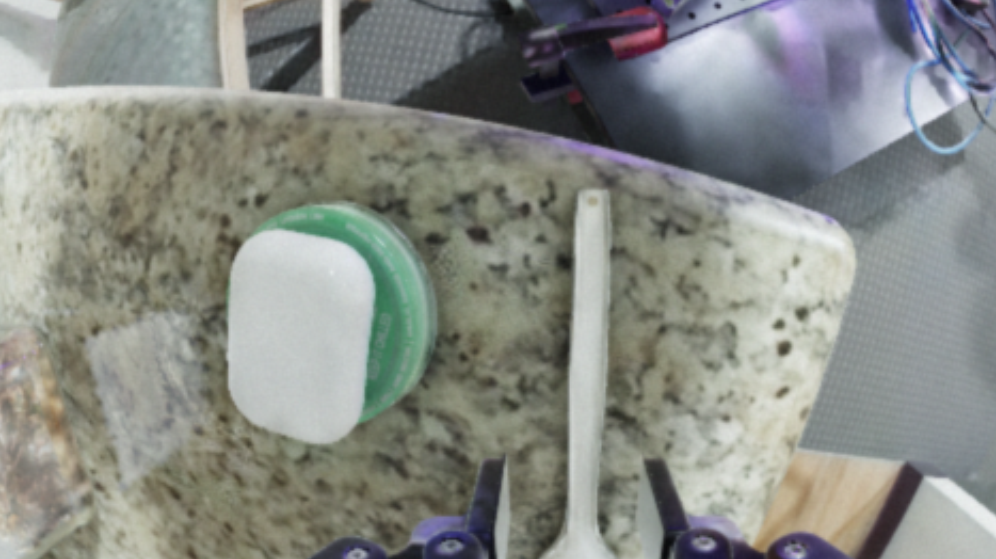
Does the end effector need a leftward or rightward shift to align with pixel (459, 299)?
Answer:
Left.
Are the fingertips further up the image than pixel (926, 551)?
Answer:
Yes.
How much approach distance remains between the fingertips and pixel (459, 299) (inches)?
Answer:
1.1 in.
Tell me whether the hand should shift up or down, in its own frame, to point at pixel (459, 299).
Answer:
Up.
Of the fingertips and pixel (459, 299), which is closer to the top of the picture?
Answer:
Pixel (459, 299).
